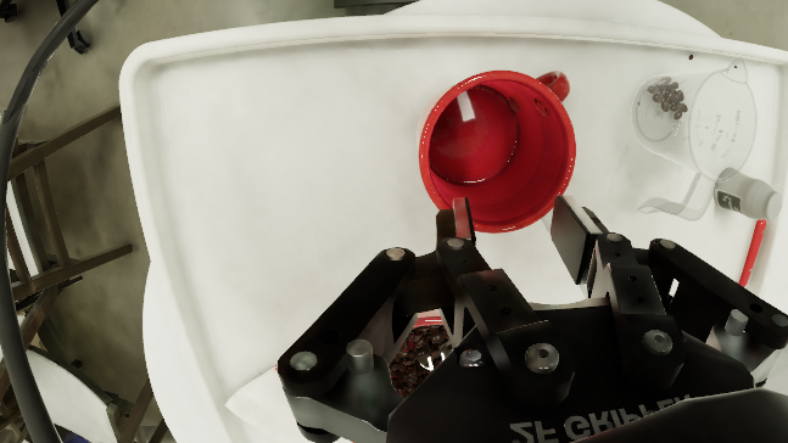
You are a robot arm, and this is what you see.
Input: How far is the grey pepper shaker displaced sideways from the gripper fingers? Measure in cm. Round it.
Output: 26 right
Input: State whether the clear measuring cup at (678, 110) appears left or right of the gripper.
Output: right
Input: Which side of the fingers is the surface at (173, 79) on, and how far over? Measure in cm. Round it.
Output: 23 left
